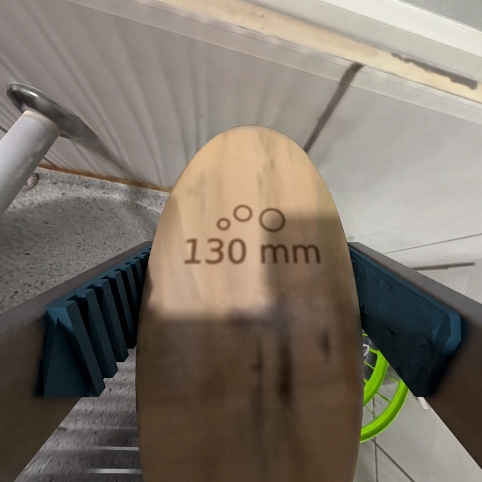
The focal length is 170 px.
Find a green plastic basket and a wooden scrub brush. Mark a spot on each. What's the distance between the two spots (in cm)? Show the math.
Green plastic basket: pixel (379, 369), depth ≈ 53.1 cm
Wooden scrub brush: pixel (261, 223), depth ≈ 6.3 cm
Offset in the image plane ≈ 55.8 cm
Depth offset = 53.1 - 6.3 = 46.8 cm
Straight-line distance = √(offset in the image plane² + depth offset²) = √(55.8² + 46.8²) = 72.8 cm
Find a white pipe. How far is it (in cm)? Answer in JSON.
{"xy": [5, 175], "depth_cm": 14.1}
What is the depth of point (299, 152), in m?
0.075
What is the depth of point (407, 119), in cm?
13.0
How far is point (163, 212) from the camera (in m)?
0.061
